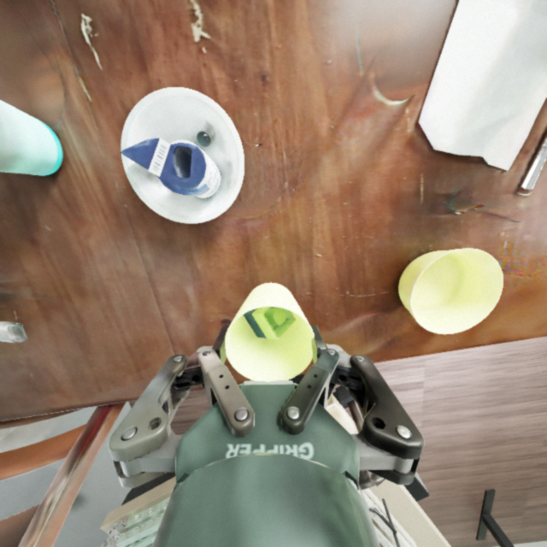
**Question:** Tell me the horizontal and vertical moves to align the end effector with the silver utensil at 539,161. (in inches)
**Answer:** 14 to the right / 7 up

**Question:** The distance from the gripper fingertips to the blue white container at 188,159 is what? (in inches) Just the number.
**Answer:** 8

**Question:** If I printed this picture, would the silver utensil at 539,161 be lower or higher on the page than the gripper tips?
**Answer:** higher

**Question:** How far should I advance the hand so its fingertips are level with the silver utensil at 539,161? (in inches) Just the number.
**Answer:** 5

